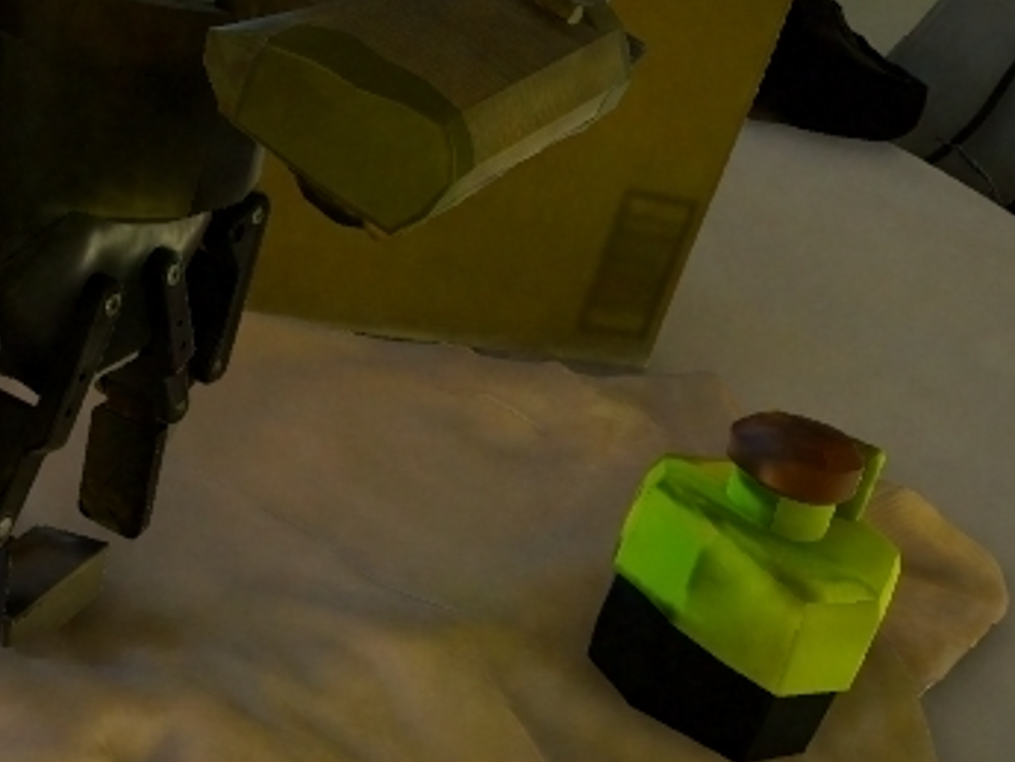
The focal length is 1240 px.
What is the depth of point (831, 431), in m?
0.374
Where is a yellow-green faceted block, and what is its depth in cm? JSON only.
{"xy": [725, 610], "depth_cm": 35.2}
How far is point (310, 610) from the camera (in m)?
0.378
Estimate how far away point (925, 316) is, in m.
0.794
